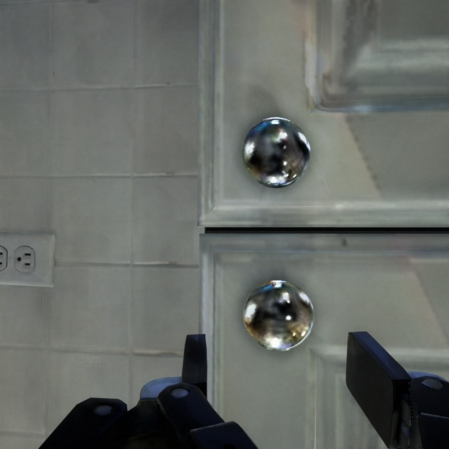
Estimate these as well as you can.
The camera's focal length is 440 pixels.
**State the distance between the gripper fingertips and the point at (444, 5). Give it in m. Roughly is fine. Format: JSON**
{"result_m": 0.19}

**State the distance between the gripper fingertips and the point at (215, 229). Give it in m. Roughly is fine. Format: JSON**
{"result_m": 0.10}

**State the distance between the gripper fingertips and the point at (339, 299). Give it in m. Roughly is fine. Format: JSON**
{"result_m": 0.07}

